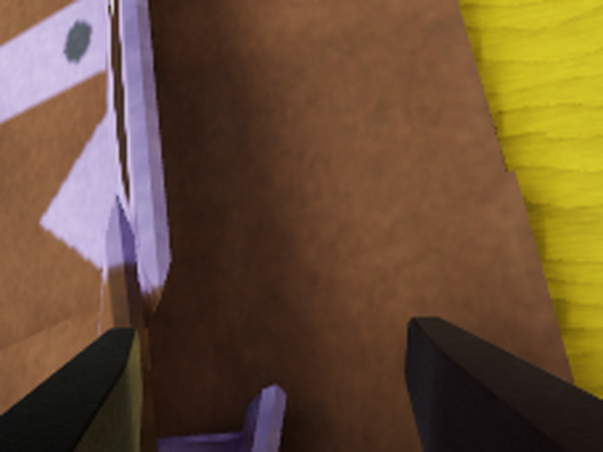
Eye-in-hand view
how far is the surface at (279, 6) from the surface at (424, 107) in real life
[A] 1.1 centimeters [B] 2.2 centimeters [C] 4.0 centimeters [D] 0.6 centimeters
[C] 4.0 centimeters
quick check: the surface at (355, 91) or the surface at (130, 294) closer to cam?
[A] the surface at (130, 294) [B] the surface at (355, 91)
[A] the surface at (130, 294)
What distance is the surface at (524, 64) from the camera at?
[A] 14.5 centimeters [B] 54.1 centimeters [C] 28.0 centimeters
[A] 14.5 centimeters
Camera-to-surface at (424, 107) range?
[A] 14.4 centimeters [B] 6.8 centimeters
[A] 14.4 centimeters
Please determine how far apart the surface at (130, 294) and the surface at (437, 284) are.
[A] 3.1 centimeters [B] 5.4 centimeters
[B] 5.4 centimeters
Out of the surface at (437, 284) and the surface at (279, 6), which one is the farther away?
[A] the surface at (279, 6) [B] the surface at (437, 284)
[A] the surface at (279, 6)
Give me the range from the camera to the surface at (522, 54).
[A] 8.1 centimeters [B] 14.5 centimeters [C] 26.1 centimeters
[B] 14.5 centimeters
